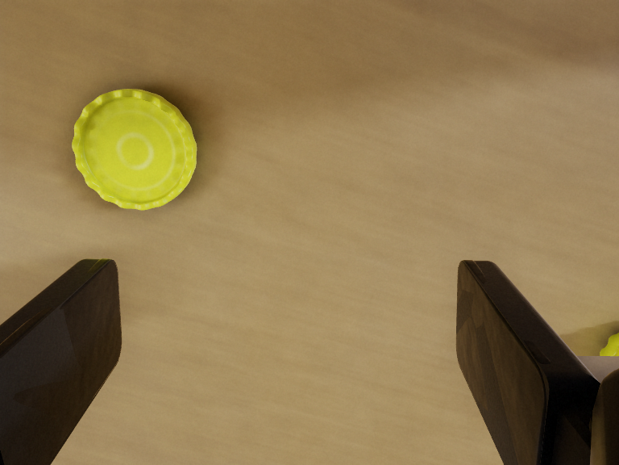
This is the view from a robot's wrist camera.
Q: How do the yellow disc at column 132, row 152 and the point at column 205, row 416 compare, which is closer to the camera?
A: Looks like the yellow disc at column 132, row 152.
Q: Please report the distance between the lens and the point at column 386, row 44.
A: It's about 0.123 meters away.
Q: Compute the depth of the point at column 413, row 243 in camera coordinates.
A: About 0.141 meters.
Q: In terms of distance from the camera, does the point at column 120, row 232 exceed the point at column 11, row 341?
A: yep
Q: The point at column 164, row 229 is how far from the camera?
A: I'd estimate 0.140 meters.
